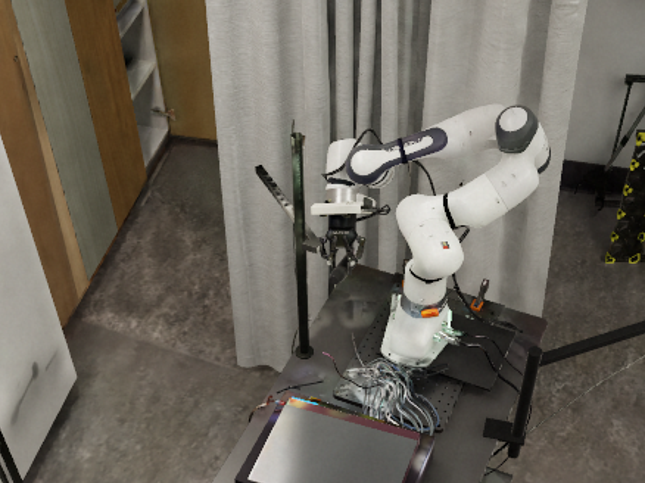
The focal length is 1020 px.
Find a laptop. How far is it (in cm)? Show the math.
Location: (364, 476)
Edge pixels: (268, 437), (406, 478)
Size in the image = √((406 − 268)² + (478 − 437)²) = 144 px
Real size ≈ 34.7 cm
Distance from the camera = focal length × real size / size in the image = 1020 × 34.7 / 144 = 245.8 cm
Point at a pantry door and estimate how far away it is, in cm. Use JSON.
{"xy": [53, 93], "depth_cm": 343.0}
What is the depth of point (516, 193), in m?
2.455
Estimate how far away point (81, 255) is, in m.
3.874
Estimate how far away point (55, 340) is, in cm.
346.6
